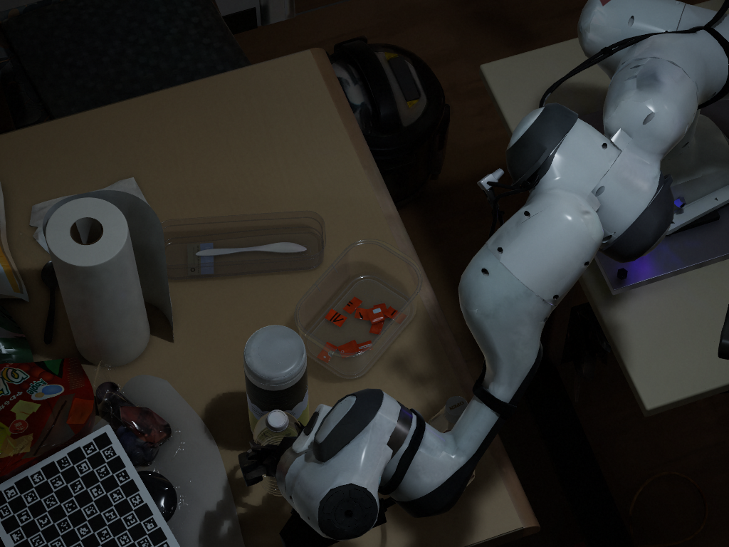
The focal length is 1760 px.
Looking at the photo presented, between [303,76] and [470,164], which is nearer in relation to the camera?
[303,76]

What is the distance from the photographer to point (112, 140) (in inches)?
108.58

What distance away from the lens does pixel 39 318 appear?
2591 millimetres

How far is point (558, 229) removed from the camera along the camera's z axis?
6.495 feet

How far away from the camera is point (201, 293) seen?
2.613m

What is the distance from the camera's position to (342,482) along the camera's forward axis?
200.6 centimetres

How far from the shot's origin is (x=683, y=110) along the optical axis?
6.828 feet

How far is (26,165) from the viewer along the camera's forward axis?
107.60 inches

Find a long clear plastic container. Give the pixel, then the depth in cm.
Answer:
(213,230), 264.9 cm

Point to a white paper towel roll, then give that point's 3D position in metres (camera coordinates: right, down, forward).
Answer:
(131, 266), at (-0.315, -0.009, 2.383)

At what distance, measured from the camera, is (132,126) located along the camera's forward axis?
277.2cm

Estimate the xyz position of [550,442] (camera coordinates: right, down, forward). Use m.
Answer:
(0.341, 0.310, 3.230)

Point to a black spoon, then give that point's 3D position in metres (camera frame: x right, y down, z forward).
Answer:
(50, 280), at (-0.466, 0.011, 2.620)

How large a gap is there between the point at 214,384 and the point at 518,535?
0.484m

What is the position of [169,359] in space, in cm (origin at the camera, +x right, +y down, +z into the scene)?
(-28.2, 12.4, 255.5)

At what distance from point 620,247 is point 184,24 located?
139.9 centimetres

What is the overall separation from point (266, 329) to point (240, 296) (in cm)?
28.7

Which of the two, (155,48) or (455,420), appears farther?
(155,48)

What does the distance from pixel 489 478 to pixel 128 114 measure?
32.84 inches

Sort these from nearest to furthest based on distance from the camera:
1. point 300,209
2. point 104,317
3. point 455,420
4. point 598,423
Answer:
point 455,420 < point 104,317 < point 300,209 < point 598,423
